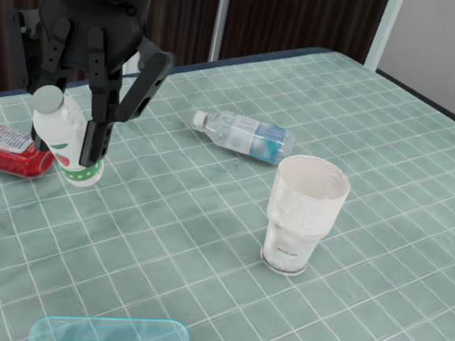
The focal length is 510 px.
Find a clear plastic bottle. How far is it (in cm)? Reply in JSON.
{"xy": [246, 129], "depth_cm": 75.7}
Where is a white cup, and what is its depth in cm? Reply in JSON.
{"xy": [291, 226], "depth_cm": 54.6}
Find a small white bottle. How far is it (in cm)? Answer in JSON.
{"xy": [59, 130], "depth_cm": 35.9}
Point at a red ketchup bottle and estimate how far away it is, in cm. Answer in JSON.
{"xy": [23, 156], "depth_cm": 65.4}
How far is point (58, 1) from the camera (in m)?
0.367
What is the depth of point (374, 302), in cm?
58.5
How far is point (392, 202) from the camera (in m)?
0.739
